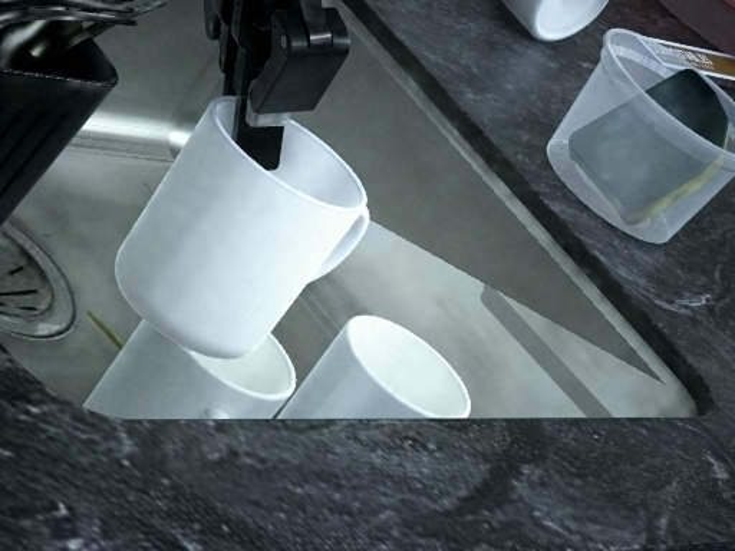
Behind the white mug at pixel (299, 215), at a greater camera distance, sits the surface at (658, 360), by 34 cm.
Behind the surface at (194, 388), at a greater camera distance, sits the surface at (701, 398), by 20 cm.
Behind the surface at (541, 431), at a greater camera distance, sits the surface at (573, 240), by 23 cm.
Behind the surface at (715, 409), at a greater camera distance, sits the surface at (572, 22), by 32 cm.
